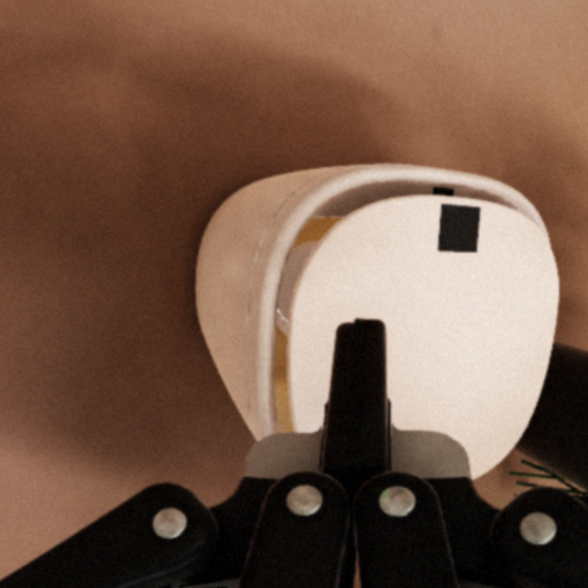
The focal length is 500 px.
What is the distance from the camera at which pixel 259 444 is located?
8.0cm

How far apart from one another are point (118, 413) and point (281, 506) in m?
0.230

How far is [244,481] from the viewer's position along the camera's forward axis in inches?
2.91

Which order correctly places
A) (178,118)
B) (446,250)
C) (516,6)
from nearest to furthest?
(446,250) → (178,118) → (516,6)

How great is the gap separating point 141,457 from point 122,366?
5.7 cm

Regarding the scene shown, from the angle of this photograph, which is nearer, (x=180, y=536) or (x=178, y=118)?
(x=180, y=536)

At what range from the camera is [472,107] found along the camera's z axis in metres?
0.305

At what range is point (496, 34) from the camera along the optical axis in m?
0.300

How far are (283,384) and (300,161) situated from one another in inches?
4.99

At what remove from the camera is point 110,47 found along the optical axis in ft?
0.743

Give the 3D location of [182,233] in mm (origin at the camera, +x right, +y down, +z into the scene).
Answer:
(-60, -31, 261)

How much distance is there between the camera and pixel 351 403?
8.0 cm

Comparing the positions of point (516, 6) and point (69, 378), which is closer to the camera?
point (69, 378)

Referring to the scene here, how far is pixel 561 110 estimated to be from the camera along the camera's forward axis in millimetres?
334

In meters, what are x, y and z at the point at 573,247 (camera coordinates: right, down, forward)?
(0.232, -0.035, 0.365)

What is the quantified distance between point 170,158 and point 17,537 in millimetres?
252

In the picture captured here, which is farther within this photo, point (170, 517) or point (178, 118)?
point (178, 118)

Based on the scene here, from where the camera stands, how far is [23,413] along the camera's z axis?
249 millimetres

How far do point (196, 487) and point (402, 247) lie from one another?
22.0cm

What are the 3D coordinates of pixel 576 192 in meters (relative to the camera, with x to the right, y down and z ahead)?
(0.232, -0.081, 0.355)

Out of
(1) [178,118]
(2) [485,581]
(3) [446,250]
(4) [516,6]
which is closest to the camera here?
(2) [485,581]

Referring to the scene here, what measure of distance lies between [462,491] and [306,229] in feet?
0.727

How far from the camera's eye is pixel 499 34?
0.301 m
